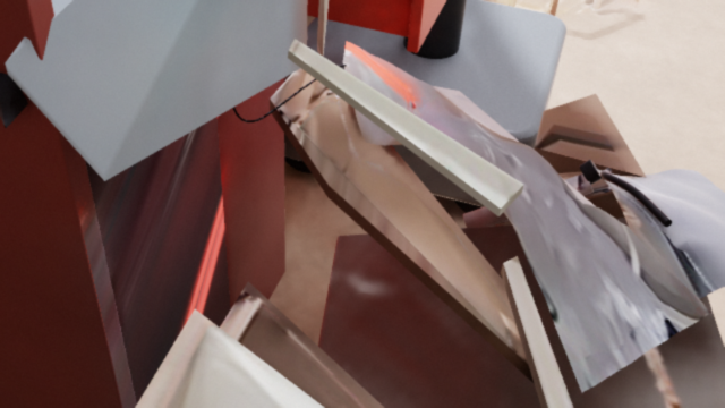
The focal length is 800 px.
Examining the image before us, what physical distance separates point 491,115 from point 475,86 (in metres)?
0.107

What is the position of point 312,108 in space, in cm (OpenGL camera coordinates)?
(-6.8, 12.9, -108.1)

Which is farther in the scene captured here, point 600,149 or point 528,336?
point 600,149

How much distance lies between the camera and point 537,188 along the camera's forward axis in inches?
40.65

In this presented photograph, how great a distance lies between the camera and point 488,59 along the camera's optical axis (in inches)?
71.58

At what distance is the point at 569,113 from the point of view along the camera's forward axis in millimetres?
1509

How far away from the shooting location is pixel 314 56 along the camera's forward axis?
91.2 centimetres

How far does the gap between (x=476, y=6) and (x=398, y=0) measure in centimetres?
84.8

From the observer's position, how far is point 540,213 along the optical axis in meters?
1.001

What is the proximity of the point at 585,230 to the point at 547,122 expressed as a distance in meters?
0.516

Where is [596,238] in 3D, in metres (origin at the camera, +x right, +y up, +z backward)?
(0.294, -0.043, -1.005)

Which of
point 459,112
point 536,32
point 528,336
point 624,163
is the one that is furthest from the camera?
point 536,32

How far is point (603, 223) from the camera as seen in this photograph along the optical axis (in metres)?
1.026

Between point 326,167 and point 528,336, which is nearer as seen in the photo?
point 528,336

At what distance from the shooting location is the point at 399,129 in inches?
33.53

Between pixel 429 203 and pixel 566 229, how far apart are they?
17.5cm

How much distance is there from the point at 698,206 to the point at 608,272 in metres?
0.320

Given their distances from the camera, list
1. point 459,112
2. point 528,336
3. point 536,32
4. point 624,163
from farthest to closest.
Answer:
point 536,32
point 624,163
point 459,112
point 528,336

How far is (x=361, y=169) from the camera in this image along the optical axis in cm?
102.3

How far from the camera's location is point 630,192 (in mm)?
1136

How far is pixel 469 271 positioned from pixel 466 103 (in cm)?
39.7

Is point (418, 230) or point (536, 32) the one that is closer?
point (418, 230)

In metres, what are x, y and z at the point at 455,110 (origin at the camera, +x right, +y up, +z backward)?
(0.133, 0.133, -1.141)
